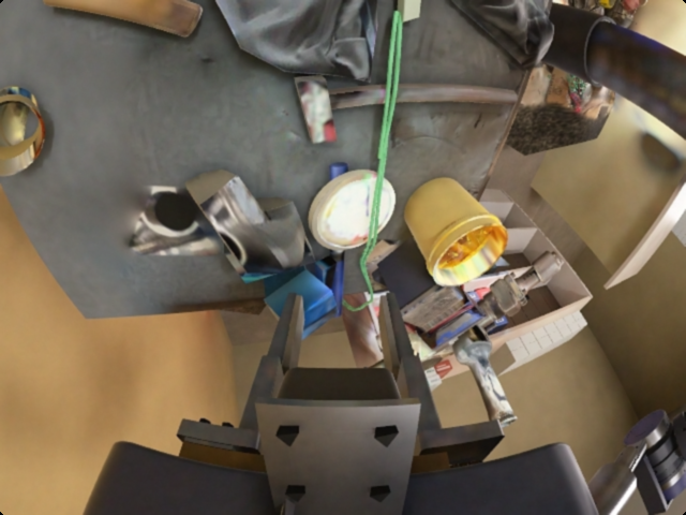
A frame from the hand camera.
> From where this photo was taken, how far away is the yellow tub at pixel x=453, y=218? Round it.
12 inches
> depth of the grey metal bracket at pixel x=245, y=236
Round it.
11 inches
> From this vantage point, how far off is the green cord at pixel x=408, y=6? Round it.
7 inches
